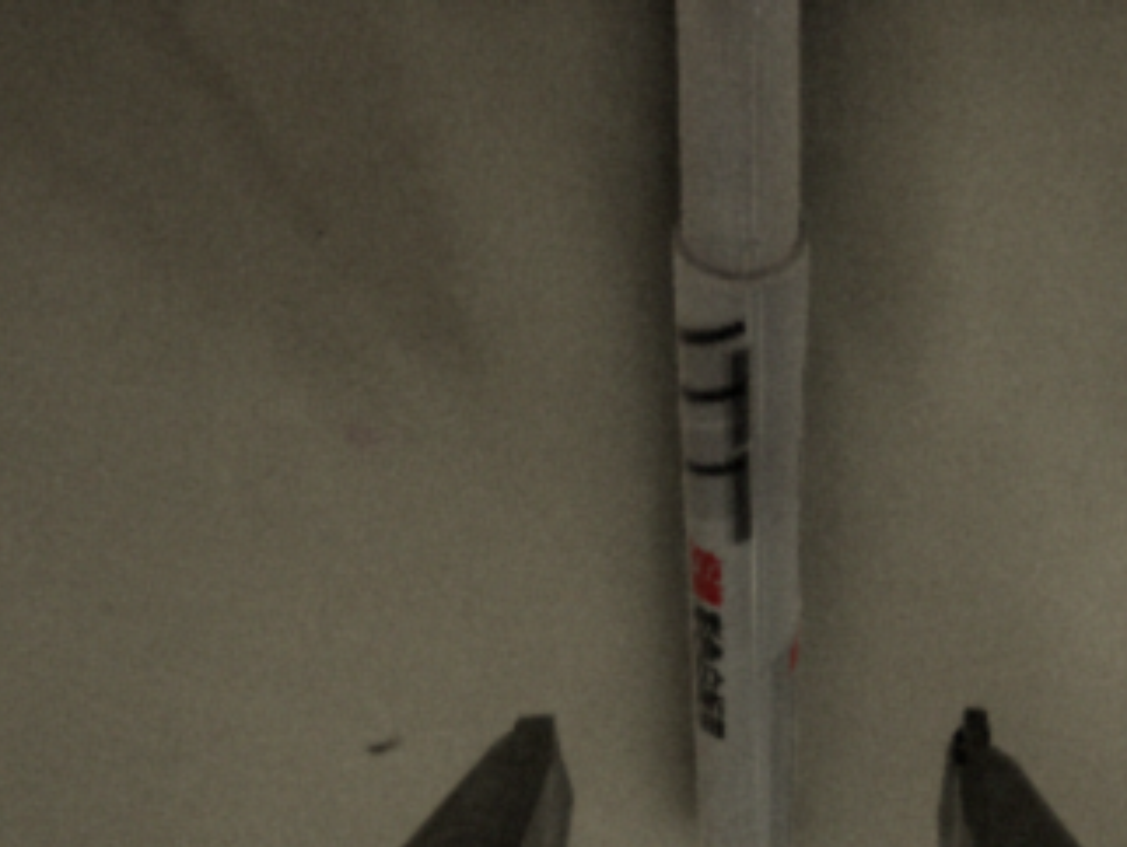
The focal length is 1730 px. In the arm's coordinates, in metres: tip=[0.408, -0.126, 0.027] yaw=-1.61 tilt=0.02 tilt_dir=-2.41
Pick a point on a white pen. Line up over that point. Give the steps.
White pen: at (754, 138)
Spot straight below the gripper: (754, 551)
Gap right in the image: about 0.000 m
Gap up in the image: about 0.042 m
Image right, in the arm's axes = (cos(yaw), sin(yaw)) = (cos(-1.61), sin(-1.61)) = (-0.039, -0.999)
Image up, in the arm's axes = (-sin(yaw), cos(yaw)) = (0.999, -0.039)
Move = gap right * image right + gap up * image up = 0.000 * (-0.039, -0.999) + 0.042 * (0.999, -0.039) = (0.042, -0.002) m
New position = tip + move = (0.408, -0.126) + (0.042, -0.002) = (0.450, -0.128) m
Length of the move = sqrt(0.042^2 + (-0.002)^2) = 0.042 m
Lined up before moving (within 0.02 m)? 0.042 >= 0.02, so no
